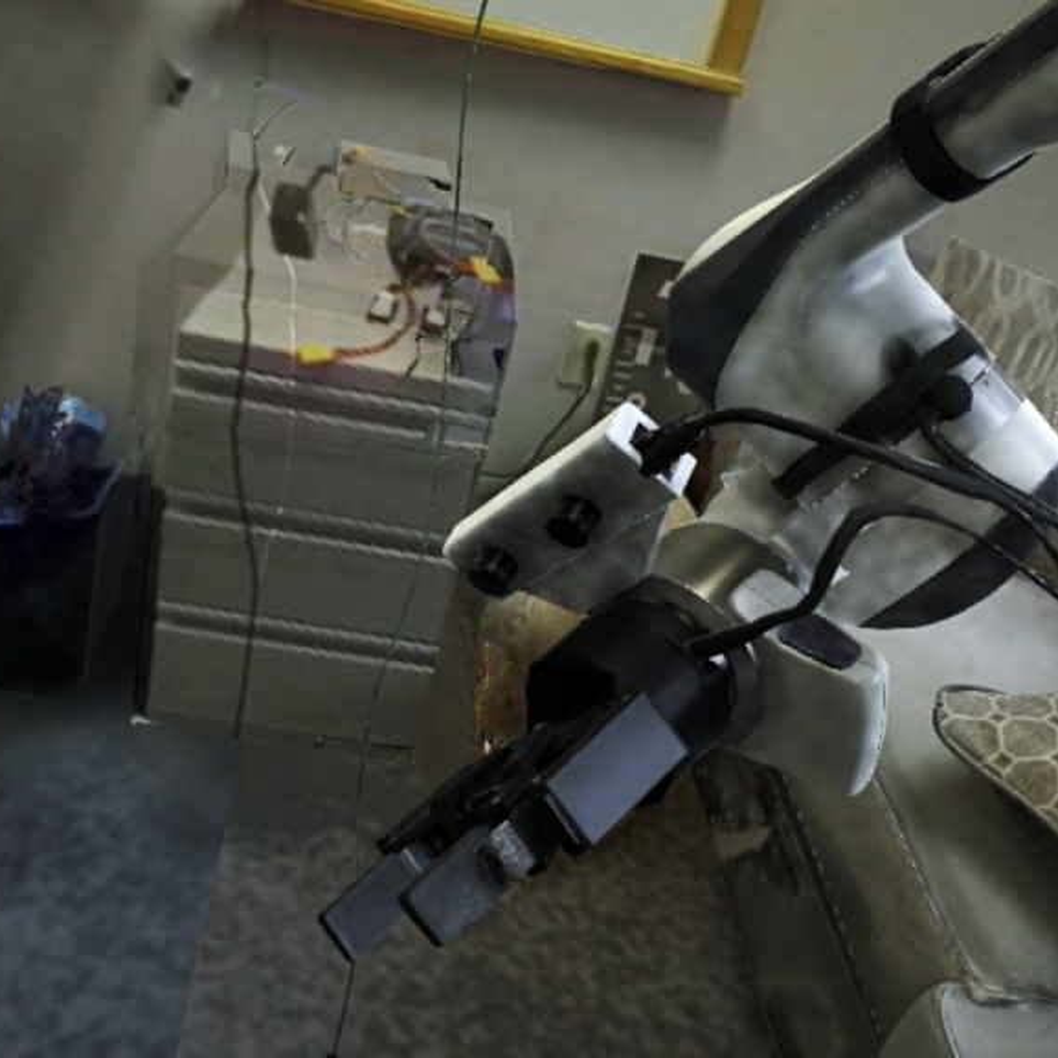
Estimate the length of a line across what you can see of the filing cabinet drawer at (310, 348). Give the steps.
Real span ≈ 15.2 cm
Endpoints: (296, 427), (318, 306)
Span in the image = sqrt((318 - 296)^2 + (427 - 306)^2) = 123 px
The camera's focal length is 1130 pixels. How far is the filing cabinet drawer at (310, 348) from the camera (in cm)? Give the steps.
Depth = focal length * real span / span in the image = 1130 * 15.2 / 123 = 139.6 cm
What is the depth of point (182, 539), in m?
1.440
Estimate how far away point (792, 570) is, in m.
0.476
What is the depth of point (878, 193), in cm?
38.8
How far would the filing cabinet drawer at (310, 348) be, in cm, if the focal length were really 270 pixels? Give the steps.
Depth = focal length * real span / span in the image = 270 * 15.2 / 123 = 33.4 cm
